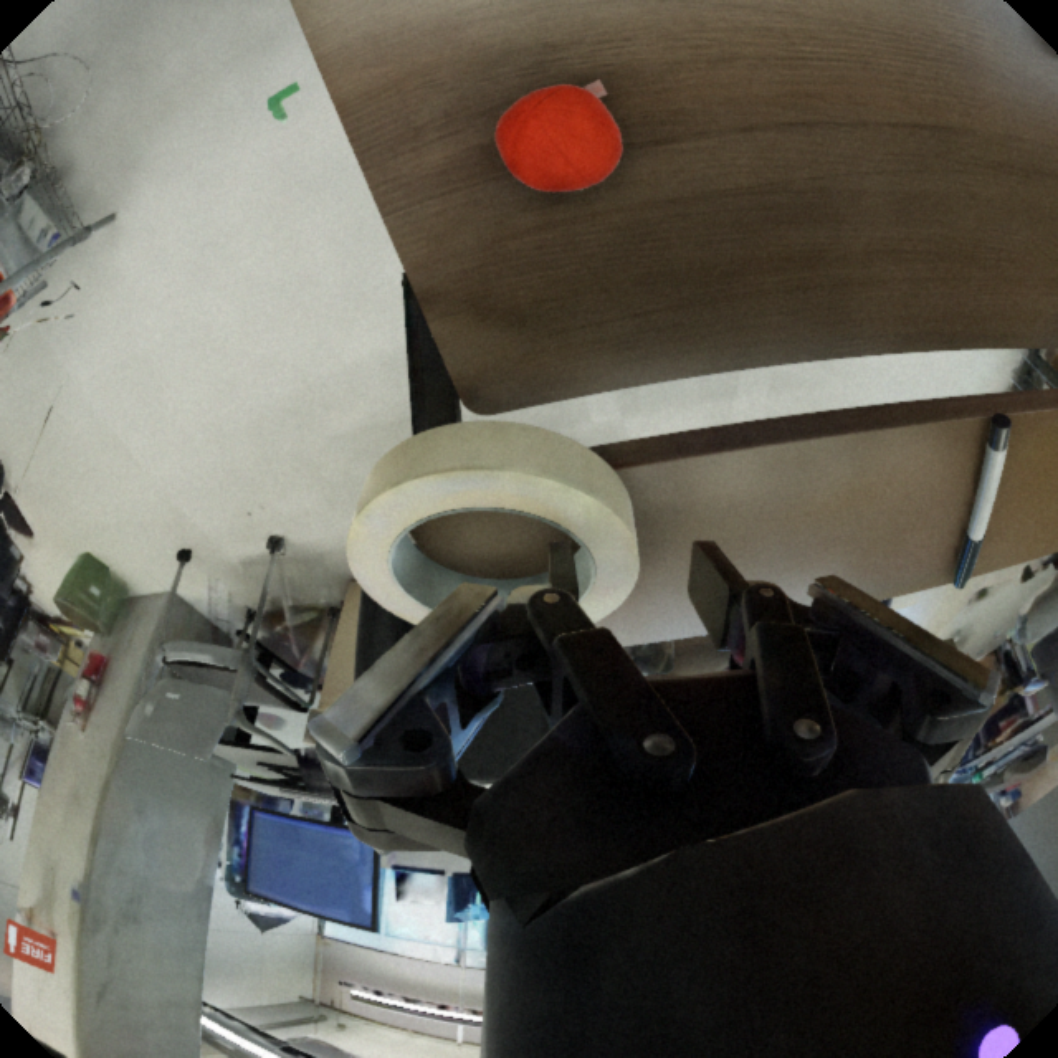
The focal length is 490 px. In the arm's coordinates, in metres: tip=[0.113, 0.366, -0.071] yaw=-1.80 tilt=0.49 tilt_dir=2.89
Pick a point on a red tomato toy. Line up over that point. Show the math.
Red tomato toy: pixel (556, 133)
Spot straight below the gripper: (628, 548)
Offset right in the image ≈ -0.024 m
Offset up in the image ≈ 0.124 m
Image right, in the arm's axes = (cos(yaw), sin(yaw)) = (cos(-1.80), sin(-1.80)) = (-0.227, -0.974)
Image up, in the arm's axes = (-sin(yaw), cos(yaw)) = (0.974, -0.227)
Move = offset right × image right + offset up × image up = -0.024 × (-0.227, -0.974) + 0.124 × (0.974, -0.227) = (0.126, -0.005) m
Goal = tip + move = (0.113, 0.366) + (0.126, -0.005) = (0.239, 0.361) m
Length of the move = √(0.126² + (-0.005)²) = 0.126 m
Lined up before moving (within 0.02 m)? 0.126 ≥ 0.02, so no
